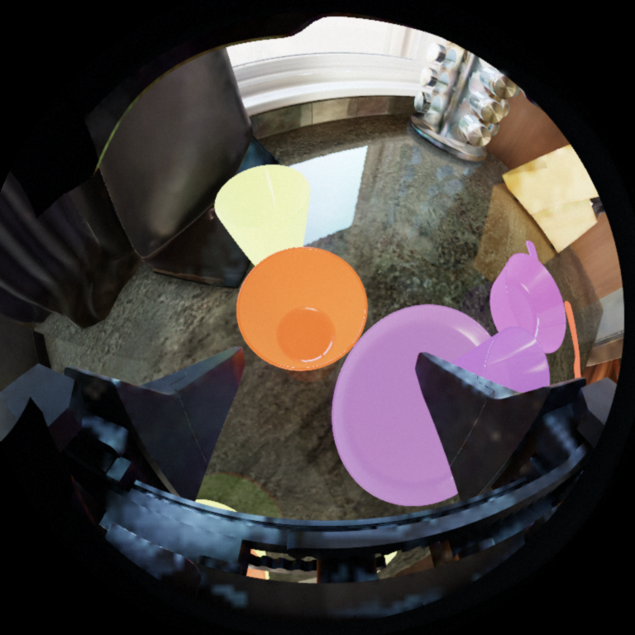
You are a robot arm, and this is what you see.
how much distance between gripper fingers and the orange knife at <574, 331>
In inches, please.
The gap is 16.1 inches.

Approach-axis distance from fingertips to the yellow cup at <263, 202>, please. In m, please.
That'd be 0.136 metres.

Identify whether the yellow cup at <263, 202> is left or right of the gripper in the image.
It's left for the yellow cup at <263, 202>.

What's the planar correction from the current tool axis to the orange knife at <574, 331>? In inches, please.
In the gripper's frame, pointing the fingers straight at the orange knife at <574, 331> calls for a shift of 15.6 inches to the right and 1.4 inches down.

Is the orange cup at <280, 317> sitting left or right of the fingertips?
My answer: left.

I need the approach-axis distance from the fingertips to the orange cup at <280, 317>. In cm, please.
About 9.8 centimetres along the axis.

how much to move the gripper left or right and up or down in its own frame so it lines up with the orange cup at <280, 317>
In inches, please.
It's 1.6 inches to the left and 0.5 inches down in the gripper's frame.

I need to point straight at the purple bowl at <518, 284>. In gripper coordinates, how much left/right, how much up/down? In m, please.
The sideways and vertical offset from the gripper's axis to the purple bowl at <518, 284> is 0.259 metres to the right and 0.021 metres up.

